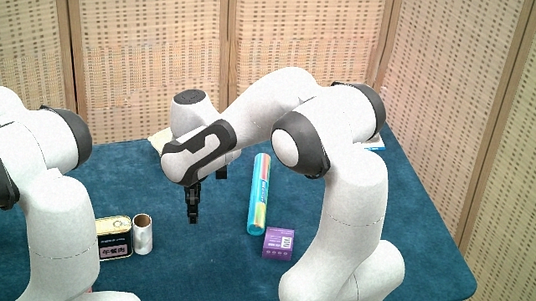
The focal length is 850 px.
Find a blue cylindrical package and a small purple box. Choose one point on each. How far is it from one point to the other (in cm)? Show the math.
Blue cylindrical package: at (255, 221), depth ≈ 212.6 cm
Small purple box: at (275, 239), depth ≈ 209.3 cm
Difference across the image ≈ 6.3 cm
Depth difference = 212.6 - 209.3 = 3.3 cm
Distance = sqrt(difference across the image^2 + depth difference^2) = sqrt(6.3^2 + 3.3^2) = 7.1 cm
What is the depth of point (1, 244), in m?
2.072
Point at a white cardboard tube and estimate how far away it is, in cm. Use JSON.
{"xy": [145, 227], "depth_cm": 201.9}
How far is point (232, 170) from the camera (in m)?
2.333
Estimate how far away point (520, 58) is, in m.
2.317
